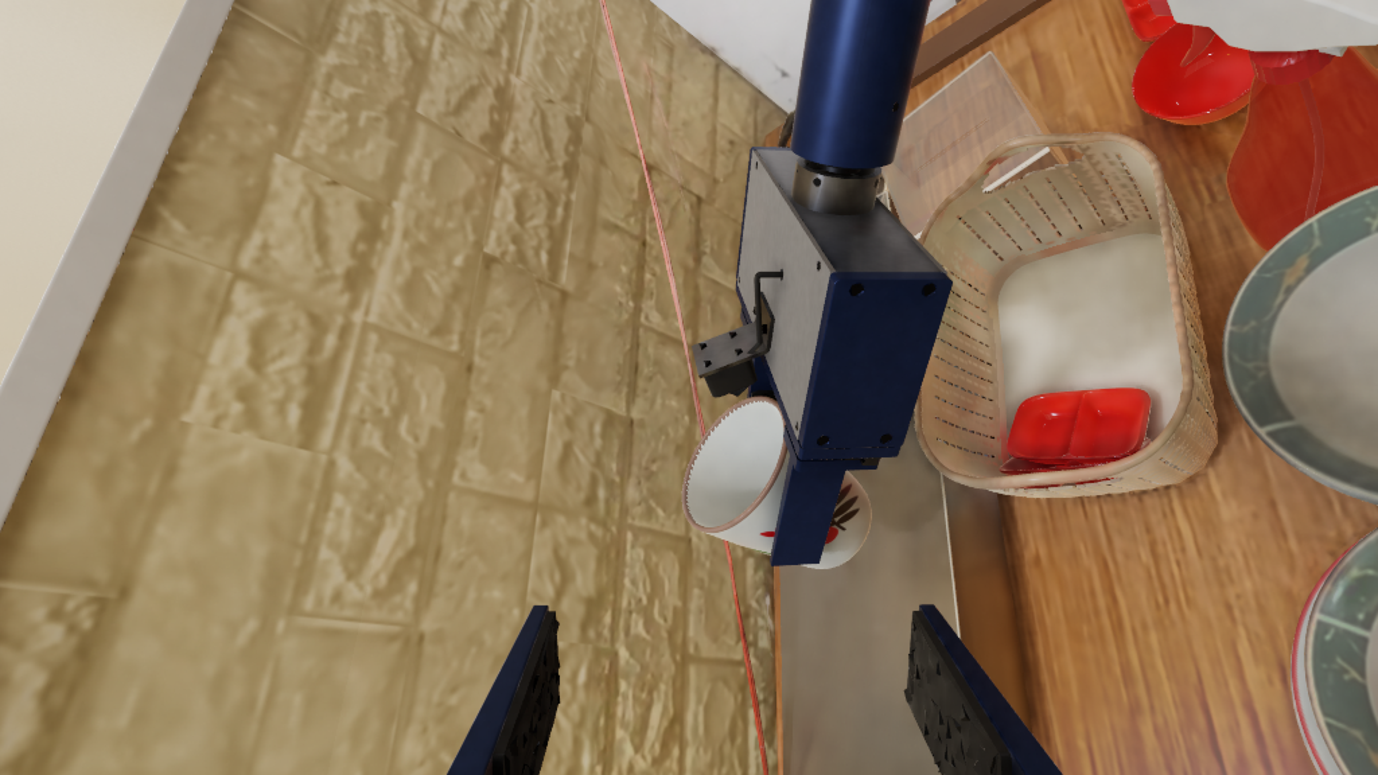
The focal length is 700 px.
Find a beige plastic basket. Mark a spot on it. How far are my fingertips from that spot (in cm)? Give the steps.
Where the fingertips would meet: pixel (733, 655), depth: about 17.6 cm
Beige plastic basket: pixel (1116, 327), depth: about 50.3 cm
Forward = object depth - fingertip depth = 50.3 - 17.6 = 32.7 cm
Right of the fingertips: about 29.5 cm
Down from the fingertips: about -11.0 cm
Distance = sqrt(forward^2 + right^2 + down^2) = sqrt(32.7^2 + 29.5^2 + (-11.0)^2) = 45.4 cm
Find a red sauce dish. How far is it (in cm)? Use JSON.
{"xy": [1042, 427], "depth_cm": 51.3}
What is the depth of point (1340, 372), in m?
0.394
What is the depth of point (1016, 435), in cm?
50.6
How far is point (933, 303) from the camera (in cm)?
25.2
